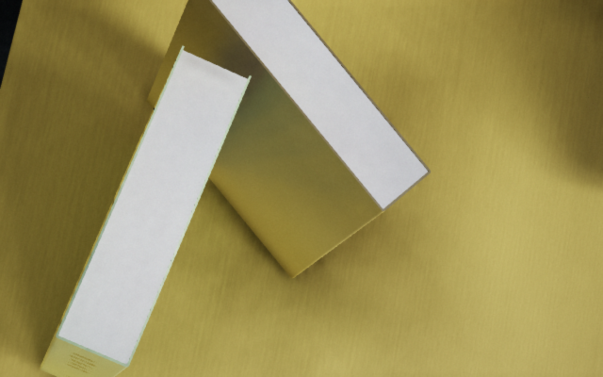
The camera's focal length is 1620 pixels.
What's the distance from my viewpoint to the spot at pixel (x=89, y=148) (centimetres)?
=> ~112.7 cm
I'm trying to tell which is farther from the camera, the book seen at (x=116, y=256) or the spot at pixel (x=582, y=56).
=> The spot at pixel (x=582, y=56)
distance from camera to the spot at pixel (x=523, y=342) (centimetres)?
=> ~116.4 cm
